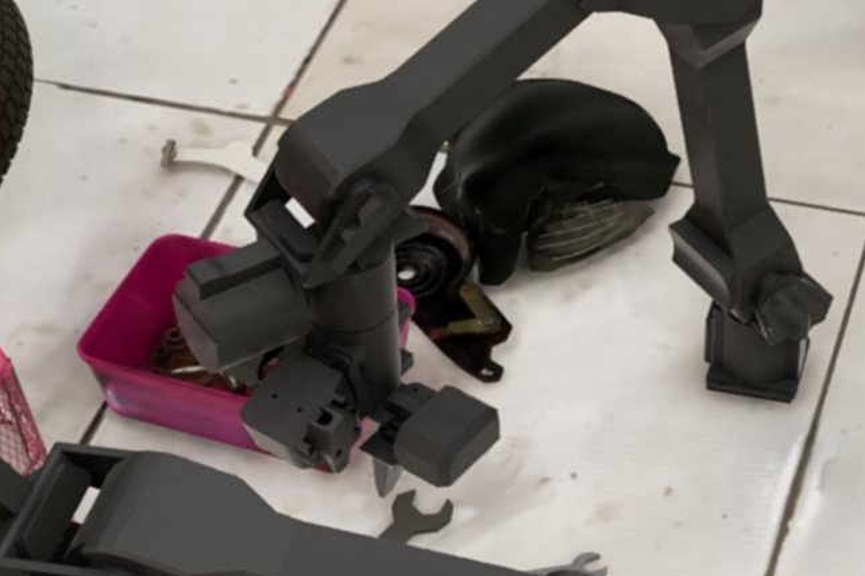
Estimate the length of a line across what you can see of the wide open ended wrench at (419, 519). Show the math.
Real span ≈ 3.8 cm
Edges: (391, 511), (442, 527)
Apparent span = √((442 − 391)² + (527 − 511)²) = 53 px
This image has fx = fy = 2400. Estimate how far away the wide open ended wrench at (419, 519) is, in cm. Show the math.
Depth = focal length × real span / apparent span = 2400 × 3.8 / 53 = 172.1 cm
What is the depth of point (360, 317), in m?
1.421
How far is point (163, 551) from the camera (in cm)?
99.7
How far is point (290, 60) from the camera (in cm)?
200.0
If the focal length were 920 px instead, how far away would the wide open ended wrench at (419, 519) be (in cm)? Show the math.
Depth = focal length × real span / apparent span = 920 × 3.8 / 53 = 66.0 cm
